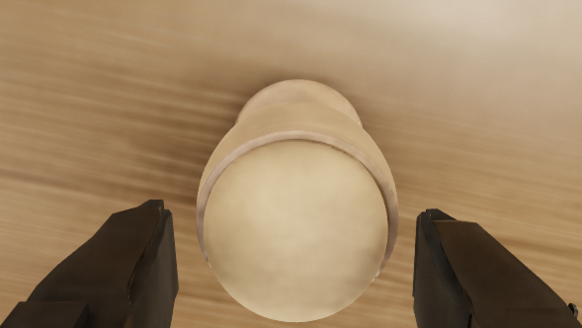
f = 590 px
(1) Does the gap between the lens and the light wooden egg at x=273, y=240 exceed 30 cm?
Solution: No.
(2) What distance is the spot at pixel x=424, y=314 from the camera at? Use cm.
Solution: 11.3 cm.
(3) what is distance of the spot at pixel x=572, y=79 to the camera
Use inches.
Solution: 7.0 in.
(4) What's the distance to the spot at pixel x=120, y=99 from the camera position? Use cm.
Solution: 18.4 cm.
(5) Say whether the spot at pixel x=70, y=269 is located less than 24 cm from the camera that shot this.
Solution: Yes.
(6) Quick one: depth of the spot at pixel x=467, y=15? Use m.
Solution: 0.172 m.
